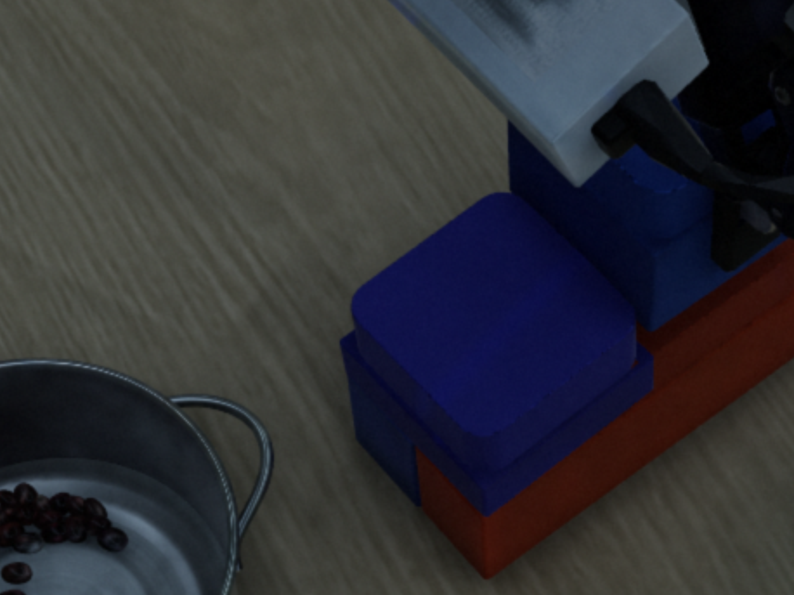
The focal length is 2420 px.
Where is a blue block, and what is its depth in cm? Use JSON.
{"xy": [394, 455], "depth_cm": 70.2}
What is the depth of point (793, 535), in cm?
70.9
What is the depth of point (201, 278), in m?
0.76
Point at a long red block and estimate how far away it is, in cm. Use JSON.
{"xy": [730, 363], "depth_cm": 70.9}
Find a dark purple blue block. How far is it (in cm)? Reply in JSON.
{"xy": [468, 365], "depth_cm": 64.8}
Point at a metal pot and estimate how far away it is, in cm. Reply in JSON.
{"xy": [56, 406], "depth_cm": 69.1}
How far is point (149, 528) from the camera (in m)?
0.71
